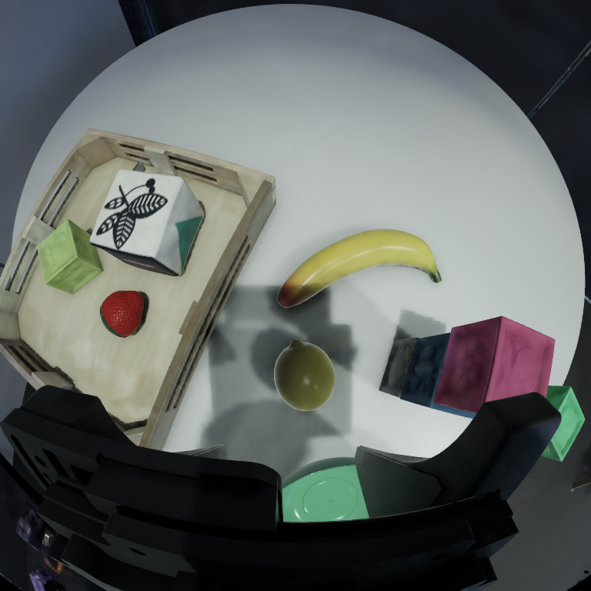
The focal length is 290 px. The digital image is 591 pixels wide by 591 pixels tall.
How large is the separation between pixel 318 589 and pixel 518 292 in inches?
16.02

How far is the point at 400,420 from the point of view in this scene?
0.266m

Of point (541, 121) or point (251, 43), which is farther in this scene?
point (541, 121)

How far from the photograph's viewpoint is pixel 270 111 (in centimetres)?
34.1

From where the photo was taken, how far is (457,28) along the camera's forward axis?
0.458 m

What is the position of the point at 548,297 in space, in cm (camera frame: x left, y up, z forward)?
(-36.7, -0.3, 30.6)

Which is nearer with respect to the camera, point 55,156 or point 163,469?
point 163,469

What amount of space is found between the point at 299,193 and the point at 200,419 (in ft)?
0.867

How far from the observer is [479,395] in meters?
0.127

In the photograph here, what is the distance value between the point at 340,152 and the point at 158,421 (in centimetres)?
35.5

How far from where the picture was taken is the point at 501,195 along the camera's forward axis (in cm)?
33.5

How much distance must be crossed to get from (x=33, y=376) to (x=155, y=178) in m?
0.240

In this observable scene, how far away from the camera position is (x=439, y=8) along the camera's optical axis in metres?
0.423

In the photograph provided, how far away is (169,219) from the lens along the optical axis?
219 mm

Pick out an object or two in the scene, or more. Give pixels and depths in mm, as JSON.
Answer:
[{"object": "magenta block", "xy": [489, 366], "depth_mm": 127}, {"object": "dark blue block", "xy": [428, 364], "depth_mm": 195}, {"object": "lemon", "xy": [312, 378], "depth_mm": 221}, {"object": "lime green block", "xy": [67, 269], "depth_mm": 234}, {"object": "toy banana", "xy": [409, 247], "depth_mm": 269}, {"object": "red strawberry toy", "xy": [116, 307], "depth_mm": 234}]

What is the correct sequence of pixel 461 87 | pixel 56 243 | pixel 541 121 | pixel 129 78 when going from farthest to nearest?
pixel 541 121 → pixel 461 87 → pixel 129 78 → pixel 56 243

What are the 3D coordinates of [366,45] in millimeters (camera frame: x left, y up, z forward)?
(-139, 488, 400)

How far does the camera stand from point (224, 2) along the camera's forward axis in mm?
599
